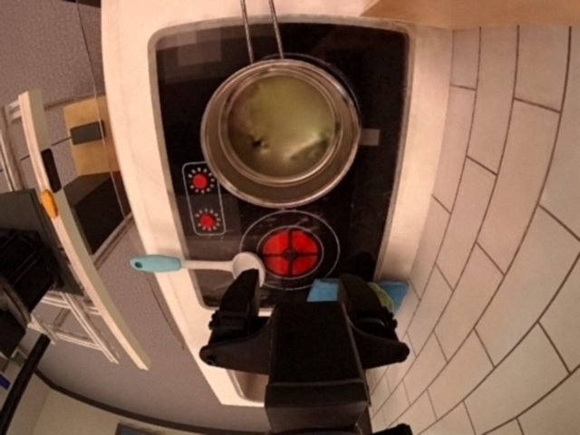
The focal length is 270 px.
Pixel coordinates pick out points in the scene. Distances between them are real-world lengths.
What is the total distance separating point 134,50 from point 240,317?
202mm

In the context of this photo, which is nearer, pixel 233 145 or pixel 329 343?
pixel 329 343

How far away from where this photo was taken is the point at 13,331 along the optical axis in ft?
0.55

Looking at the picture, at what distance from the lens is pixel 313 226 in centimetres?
22.8

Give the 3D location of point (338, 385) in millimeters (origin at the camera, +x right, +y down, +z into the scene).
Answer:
(14, 49, 66)

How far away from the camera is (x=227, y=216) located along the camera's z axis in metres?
0.22

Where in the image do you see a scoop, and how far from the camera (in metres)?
[243,263], 0.245 metres

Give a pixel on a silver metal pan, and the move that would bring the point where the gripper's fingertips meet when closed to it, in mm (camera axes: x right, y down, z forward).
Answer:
(265, 132), offset (-25, -107, 11)

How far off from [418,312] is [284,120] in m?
0.22

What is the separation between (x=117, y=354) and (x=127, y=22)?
520mm

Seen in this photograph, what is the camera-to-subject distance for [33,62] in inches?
22.98

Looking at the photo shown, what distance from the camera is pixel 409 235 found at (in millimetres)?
240

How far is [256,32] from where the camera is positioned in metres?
0.15

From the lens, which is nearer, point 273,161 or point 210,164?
point 210,164

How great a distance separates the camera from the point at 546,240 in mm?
91

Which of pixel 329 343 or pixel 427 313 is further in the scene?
pixel 427 313

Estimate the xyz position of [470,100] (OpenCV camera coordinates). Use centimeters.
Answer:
(12.8, -8.3, 14.6)

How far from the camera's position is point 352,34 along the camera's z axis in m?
0.15

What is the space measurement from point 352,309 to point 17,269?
34.0 centimetres
